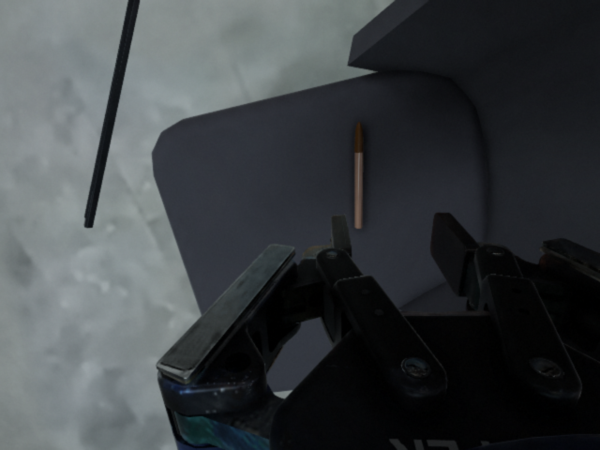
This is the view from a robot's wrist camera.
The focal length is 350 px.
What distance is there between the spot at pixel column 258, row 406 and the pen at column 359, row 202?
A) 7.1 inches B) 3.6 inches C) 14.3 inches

C

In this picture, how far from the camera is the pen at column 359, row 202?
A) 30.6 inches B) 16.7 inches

B

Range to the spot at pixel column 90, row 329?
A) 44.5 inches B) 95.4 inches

A

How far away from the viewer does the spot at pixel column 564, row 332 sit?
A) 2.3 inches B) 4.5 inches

B

